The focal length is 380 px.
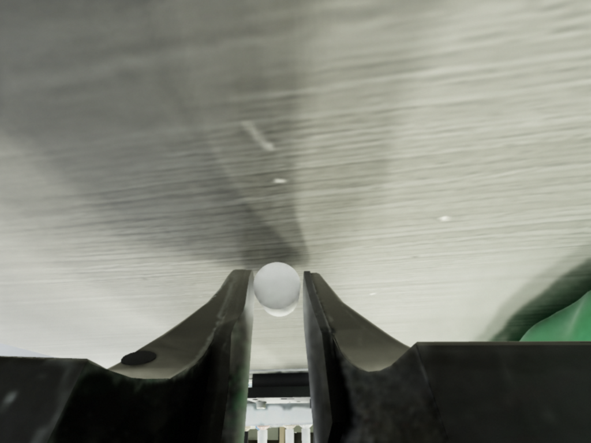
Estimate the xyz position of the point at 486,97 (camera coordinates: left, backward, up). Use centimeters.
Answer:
(-3.9, -7.8, 2.6)

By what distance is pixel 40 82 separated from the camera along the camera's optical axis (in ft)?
0.246

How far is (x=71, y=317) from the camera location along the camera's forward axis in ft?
0.725

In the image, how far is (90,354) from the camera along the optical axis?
0.318 meters

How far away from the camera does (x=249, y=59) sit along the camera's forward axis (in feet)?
0.231

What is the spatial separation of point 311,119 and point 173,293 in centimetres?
13.2

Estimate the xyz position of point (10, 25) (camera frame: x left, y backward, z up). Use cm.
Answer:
(4.9, -6.5, 3.3)

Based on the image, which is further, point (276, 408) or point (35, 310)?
point (276, 408)

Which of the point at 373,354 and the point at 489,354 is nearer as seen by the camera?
the point at 489,354

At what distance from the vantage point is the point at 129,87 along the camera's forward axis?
7.6 centimetres

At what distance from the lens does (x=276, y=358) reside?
334mm

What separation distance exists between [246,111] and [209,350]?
2.05 inches

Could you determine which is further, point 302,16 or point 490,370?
point 302,16

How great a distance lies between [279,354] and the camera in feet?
1.043

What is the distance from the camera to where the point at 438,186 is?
0.347ft

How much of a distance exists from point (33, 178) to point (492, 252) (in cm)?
15.3

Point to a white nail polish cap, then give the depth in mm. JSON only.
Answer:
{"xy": [272, 294], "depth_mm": 125}

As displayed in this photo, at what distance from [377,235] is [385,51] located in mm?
73
